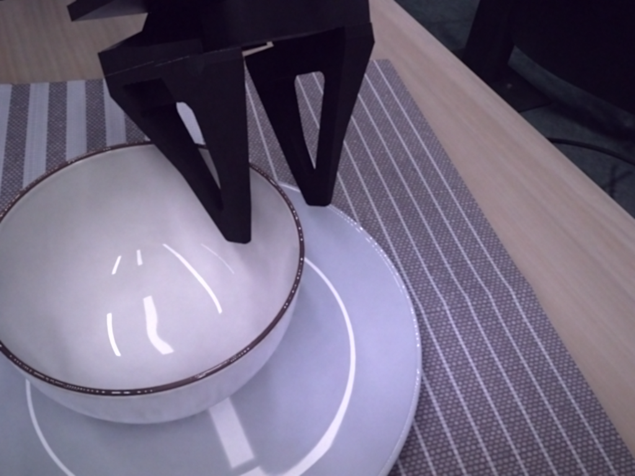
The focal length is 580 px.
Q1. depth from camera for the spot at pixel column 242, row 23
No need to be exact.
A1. 0.19 meters

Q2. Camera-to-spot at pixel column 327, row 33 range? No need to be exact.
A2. 0.23 meters

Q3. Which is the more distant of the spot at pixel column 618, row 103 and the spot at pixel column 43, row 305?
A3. the spot at pixel column 618, row 103

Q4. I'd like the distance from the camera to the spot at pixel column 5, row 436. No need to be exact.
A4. 0.22 meters

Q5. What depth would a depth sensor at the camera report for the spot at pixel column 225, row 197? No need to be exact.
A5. 0.22 meters

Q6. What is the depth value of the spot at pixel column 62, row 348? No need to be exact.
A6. 0.23 meters

